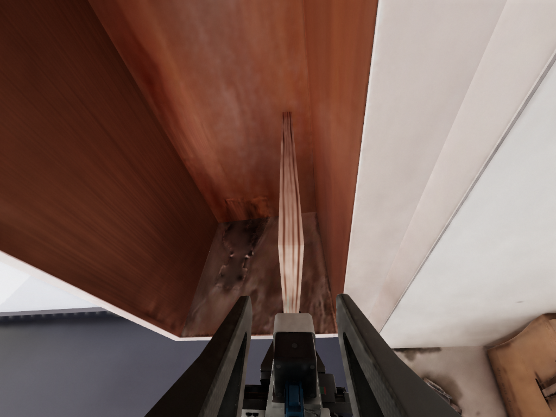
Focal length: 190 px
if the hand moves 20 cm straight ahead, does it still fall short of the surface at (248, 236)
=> yes
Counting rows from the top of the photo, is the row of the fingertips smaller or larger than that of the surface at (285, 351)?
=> smaller
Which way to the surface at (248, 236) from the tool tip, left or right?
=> left
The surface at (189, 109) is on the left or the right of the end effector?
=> left
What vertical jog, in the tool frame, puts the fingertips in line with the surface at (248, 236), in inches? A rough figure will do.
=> 8 in down
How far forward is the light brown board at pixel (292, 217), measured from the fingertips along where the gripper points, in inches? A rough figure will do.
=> 2 in
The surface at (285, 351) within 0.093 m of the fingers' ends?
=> yes
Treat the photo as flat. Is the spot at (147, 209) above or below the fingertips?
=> above
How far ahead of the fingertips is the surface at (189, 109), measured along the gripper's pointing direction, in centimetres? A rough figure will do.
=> 32 cm
